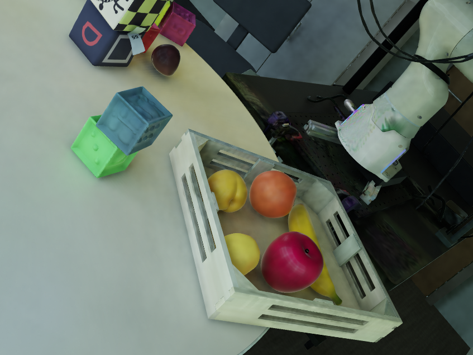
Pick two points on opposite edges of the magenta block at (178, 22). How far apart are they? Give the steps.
Actual size ≈ 7.6 cm
Edges: (168, 39), (187, 9)
Size in the image = √((187 − 168)² + (39 − 9)²) = 36 px
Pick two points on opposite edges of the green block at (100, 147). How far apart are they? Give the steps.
Actual size ≈ 7.8 cm
Edges: (82, 129), (123, 170)
Size in the image = √((123 − 82)² + (170 − 129)²) = 58 px
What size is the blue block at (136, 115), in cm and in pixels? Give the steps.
Actual size ≈ 7.5 cm
Edges: (112, 141), (154, 97)
Size in the image = √((154 − 112)² + (141 − 97)²) = 61 px
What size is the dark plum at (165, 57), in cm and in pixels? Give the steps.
Actual size ≈ 5.2 cm
Edges: (159, 71), (172, 45)
Size in the image = √((172 − 159)² + (71 − 45)²) = 29 px
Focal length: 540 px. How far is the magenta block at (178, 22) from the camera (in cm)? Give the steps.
Distance from the camera = focal length × actual size / size in the image = 540 × 7.6 / 36 = 114.0 cm
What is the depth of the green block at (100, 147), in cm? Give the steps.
Distance from the camera = focal length × actual size / size in the image = 540 × 7.8 / 58 = 72.6 cm
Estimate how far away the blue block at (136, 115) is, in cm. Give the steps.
Distance from the camera = focal length × actual size / size in the image = 540 × 7.5 / 61 = 66.4 cm
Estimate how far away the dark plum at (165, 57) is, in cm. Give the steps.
Distance from the camera = focal length × actual size / size in the image = 540 × 5.2 / 29 = 96.8 cm
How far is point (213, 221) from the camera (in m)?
0.661
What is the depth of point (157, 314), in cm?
57.5
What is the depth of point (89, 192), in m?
0.644
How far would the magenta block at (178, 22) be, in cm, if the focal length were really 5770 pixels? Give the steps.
Distance from the camera = focal length × actual size / size in the image = 5770 × 7.6 / 36 = 1218.1 cm
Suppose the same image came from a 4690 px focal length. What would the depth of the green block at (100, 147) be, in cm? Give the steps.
Distance from the camera = focal length × actual size / size in the image = 4690 × 7.8 / 58 = 630.7 cm
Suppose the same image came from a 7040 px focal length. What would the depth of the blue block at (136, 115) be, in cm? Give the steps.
Distance from the camera = focal length × actual size / size in the image = 7040 × 7.5 / 61 = 865.6 cm
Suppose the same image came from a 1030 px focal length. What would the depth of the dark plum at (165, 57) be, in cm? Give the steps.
Distance from the camera = focal length × actual size / size in the image = 1030 × 5.2 / 29 = 184.7 cm
